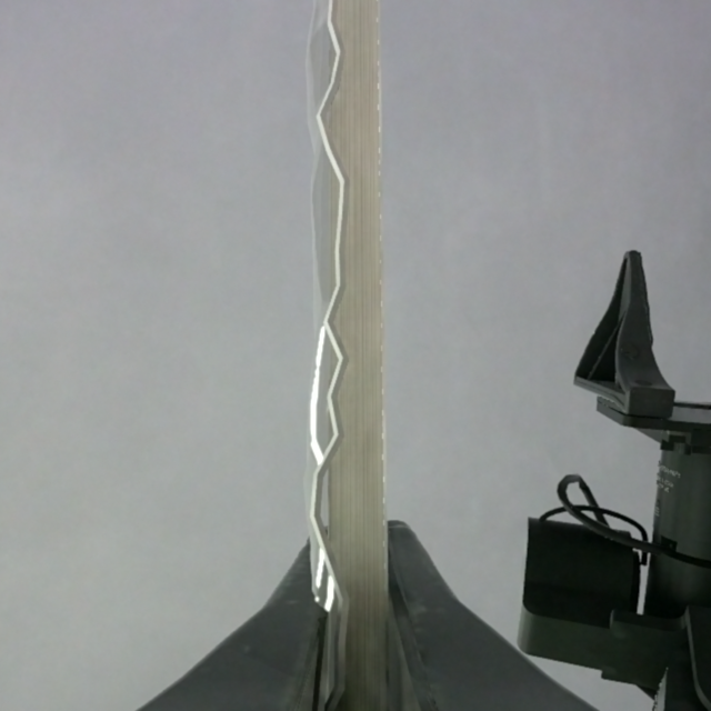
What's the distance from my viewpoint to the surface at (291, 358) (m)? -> The depth is 0.620 m.
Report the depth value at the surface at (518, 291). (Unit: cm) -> The surface at (518, 291) sits about 60.6 cm away.
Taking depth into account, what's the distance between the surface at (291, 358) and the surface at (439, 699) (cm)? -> Around 54.9 cm.
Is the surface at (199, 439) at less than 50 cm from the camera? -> no
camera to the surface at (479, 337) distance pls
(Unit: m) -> 0.613 m, roughly.
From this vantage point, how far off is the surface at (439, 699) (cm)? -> The depth is 7.5 cm.
